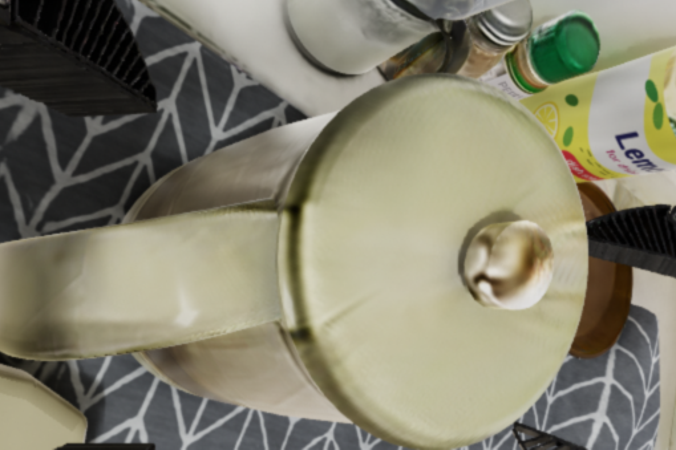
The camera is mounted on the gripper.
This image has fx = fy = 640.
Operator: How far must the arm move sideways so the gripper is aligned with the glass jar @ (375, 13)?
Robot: Right 5.5 cm
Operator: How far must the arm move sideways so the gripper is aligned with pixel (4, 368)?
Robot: Left 8.5 cm
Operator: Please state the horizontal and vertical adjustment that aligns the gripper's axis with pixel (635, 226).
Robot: Right 18.1 cm and up 2.1 cm
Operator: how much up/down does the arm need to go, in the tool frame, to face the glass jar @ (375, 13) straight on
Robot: Up 13.7 cm
